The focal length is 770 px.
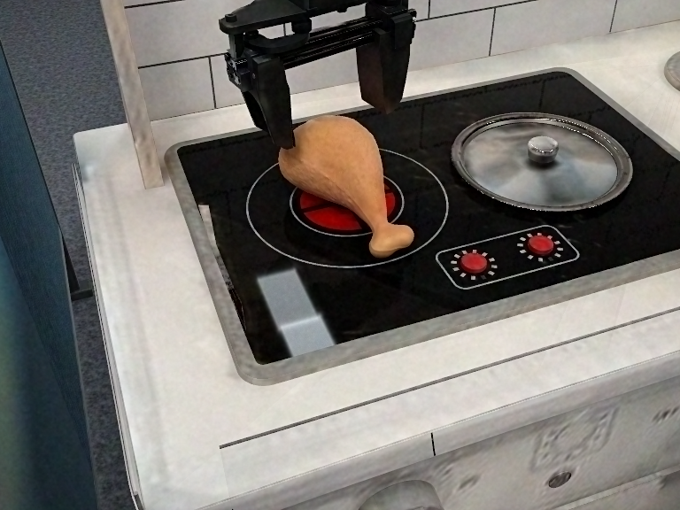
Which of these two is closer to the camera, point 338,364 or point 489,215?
point 338,364

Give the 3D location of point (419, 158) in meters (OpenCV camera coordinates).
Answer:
(0.045, -0.055, 0.443)

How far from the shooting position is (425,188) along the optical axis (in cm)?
42.1

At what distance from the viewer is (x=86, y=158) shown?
45.7 centimetres

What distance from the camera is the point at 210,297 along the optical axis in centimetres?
36.4

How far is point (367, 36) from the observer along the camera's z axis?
0.374 metres

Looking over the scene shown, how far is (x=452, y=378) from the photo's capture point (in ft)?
0.934

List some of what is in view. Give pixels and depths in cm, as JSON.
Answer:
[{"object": "silver pot lid", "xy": [503, 170], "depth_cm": 42.6}, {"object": "toy chicken drumstick", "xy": [339, 172], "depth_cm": 38.3}]

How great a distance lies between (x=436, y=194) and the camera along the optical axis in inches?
16.40

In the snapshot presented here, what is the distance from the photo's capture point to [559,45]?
1.834 feet

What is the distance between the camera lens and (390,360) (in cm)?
33.2

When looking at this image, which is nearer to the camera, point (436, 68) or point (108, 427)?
point (436, 68)

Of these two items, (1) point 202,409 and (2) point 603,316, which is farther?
(2) point 603,316

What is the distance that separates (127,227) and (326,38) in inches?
5.64

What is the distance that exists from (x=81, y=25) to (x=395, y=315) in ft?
6.677

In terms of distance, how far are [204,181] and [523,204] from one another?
0.569ft

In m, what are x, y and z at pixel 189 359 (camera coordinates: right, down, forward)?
(-0.065, 0.045, 0.335)

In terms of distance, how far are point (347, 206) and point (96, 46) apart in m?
1.832
